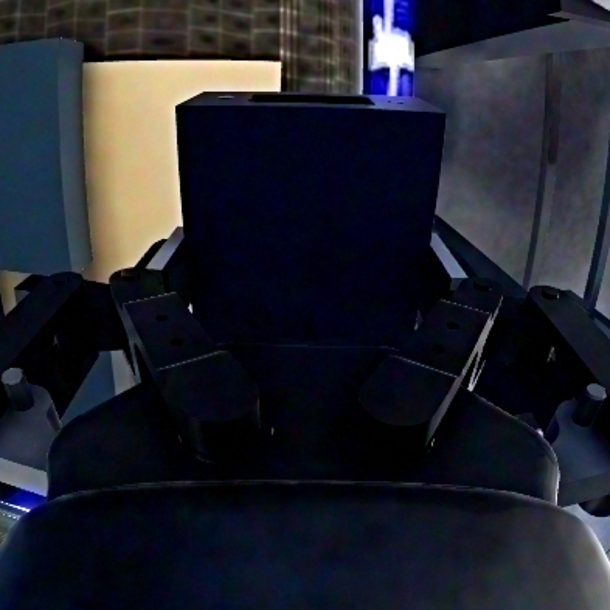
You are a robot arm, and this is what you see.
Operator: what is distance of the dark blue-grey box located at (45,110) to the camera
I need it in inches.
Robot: It's roughly 8.0 in from the lens.
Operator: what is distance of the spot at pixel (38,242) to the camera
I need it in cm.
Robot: Looks like 24.3 cm.
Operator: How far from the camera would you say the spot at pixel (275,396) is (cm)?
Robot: About 7.4 cm.
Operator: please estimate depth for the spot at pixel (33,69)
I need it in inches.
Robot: Roughly 7.5 in from the viewpoint.
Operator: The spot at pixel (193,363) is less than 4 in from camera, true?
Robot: yep
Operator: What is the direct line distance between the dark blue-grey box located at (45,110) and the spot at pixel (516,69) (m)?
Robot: approx 1.183 m
